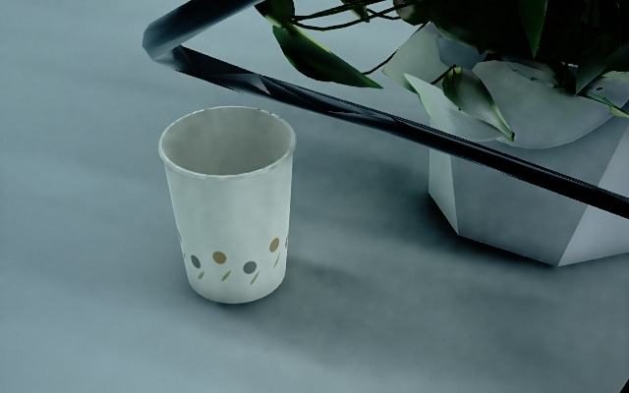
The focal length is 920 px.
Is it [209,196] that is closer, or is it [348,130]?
[209,196]

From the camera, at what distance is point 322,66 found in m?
0.54

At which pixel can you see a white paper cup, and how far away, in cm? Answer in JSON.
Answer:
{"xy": [245, 254], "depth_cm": 46.2}

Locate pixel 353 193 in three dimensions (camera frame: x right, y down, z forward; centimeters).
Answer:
(2.4, -0.2, 56.5)

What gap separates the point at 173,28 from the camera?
0.14 metres

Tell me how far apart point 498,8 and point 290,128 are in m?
0.14

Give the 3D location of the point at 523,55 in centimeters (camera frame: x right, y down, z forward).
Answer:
(9.8, -6.6, 43.0)

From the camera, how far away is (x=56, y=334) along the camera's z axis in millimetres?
465

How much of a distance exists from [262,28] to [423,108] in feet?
0.59

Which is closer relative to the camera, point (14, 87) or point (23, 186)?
point (23, 186)

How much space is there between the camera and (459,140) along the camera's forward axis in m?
0.25

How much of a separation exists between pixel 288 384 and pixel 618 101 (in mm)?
206

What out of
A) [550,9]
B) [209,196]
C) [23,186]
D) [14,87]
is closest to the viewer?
[550,9]

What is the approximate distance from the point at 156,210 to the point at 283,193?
12.3 centimetres

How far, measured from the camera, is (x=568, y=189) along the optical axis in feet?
0.81

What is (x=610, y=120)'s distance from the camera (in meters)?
0.45

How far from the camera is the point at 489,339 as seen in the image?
460 mm

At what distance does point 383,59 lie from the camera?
713 millimetres
